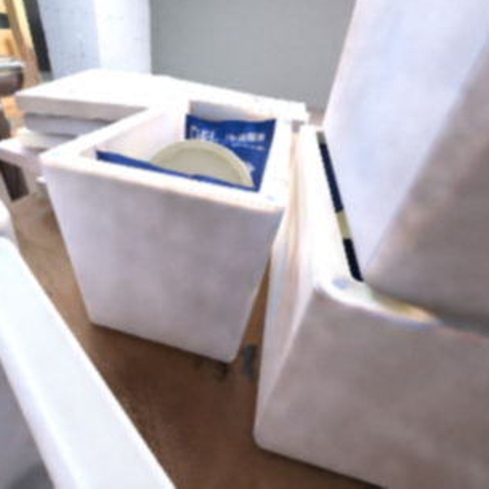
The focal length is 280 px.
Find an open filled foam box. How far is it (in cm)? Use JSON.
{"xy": [173, 281], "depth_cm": 18.8}
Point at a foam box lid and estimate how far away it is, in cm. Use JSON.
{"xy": [137, 96], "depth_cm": 33.0}
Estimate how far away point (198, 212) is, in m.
0.150
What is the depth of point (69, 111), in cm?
29.4
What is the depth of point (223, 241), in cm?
15.7
